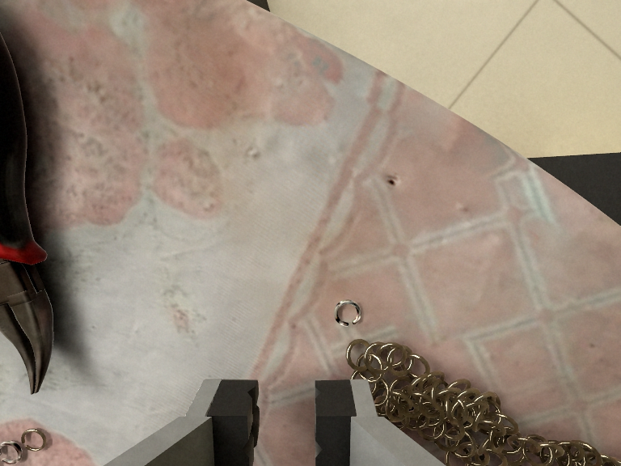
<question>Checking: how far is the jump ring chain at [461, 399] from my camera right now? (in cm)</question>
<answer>11.5</answer>
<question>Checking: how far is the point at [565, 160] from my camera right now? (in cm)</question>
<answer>53.0</answer>
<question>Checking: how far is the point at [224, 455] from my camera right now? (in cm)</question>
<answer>8.4</answer>
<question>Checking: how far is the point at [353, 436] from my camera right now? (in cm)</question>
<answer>8.2</answer>
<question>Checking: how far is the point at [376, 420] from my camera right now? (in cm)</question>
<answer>8.1</answer>
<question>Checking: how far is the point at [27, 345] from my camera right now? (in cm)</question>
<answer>11.2</answer>
